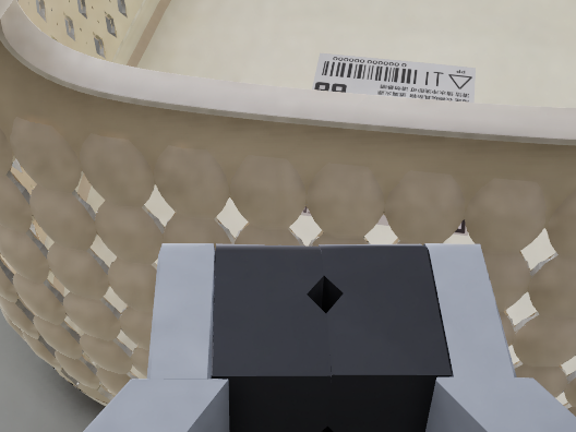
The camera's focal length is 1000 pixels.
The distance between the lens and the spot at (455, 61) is 0.346 meters.
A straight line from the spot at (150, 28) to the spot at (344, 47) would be 0.073 meters long.
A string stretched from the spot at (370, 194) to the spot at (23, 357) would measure 0.149 meters.
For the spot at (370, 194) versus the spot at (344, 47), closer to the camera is the spot at (370, 194).
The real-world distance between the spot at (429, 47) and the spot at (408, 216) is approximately 0.205 meters.
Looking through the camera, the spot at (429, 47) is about 0.352 meters away.
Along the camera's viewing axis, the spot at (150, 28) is 0.367 meters out.
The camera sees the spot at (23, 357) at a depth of 0.270 meters.
